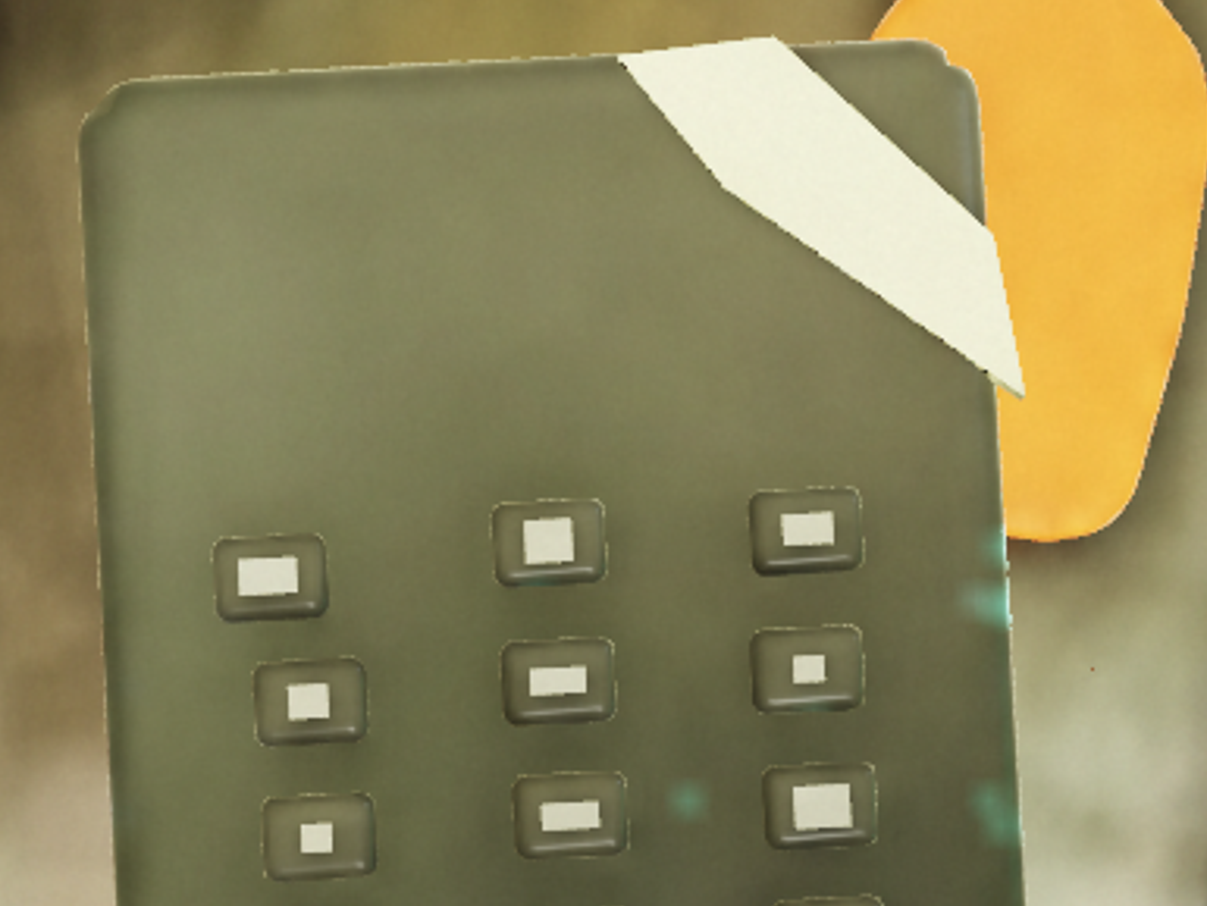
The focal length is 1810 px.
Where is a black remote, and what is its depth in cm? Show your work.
Location: (634, 885)
Edge pixels: (109, 796), (1018, 750)
Apparent size = sqrt((1018 - 109)**2 + (796 - 750)**2) = 910 px
Physical size ~ 5.0 cm
Depth = focal length * physical size / apparent size = 1810 * 5.0 / 910 = 9.9 cm
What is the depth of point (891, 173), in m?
0.10
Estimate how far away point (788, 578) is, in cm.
10.1
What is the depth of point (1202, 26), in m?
0.28
